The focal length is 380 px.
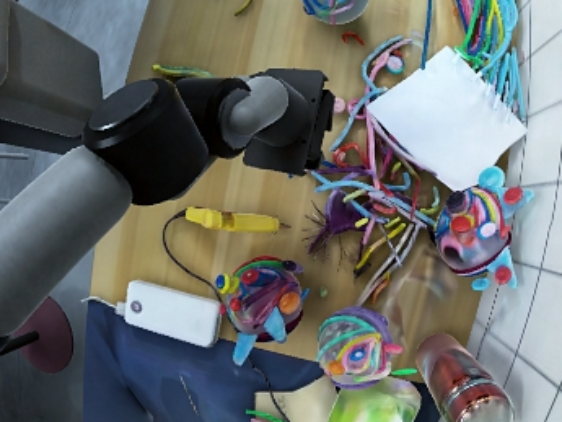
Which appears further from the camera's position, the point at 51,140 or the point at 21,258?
the point at 51,140

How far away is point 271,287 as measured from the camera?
17.05 inches

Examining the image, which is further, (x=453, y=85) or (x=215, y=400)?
(x=215, y=400)

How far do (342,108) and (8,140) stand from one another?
24.47 inches

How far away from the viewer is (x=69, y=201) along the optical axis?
0.602 feet

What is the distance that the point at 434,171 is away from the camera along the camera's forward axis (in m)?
0.460

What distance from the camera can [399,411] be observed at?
44.0 cm

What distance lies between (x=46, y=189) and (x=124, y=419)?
56.6 centimetres

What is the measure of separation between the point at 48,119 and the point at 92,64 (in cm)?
15.3

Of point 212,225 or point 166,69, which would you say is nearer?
point 212,225

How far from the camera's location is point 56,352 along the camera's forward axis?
135.1 cm

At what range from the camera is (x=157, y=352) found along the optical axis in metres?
0.563

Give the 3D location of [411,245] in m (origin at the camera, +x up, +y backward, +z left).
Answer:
(-0.044, -0.502, -0.178)

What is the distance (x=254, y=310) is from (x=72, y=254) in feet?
0.898

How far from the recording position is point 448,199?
43.0cm

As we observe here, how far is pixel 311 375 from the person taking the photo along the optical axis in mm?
533

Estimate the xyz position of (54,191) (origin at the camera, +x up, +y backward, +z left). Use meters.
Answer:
(0.013, -0.182, 0.122)
